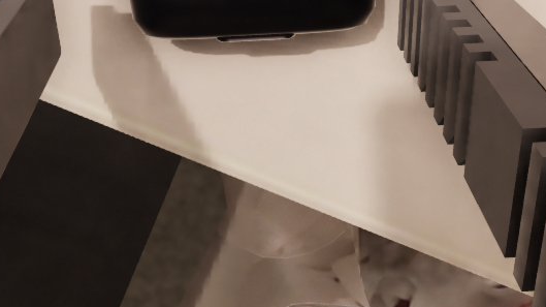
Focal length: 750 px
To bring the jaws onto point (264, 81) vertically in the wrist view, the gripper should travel 21 millimetres down.
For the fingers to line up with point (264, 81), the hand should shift 5 millimetres right.
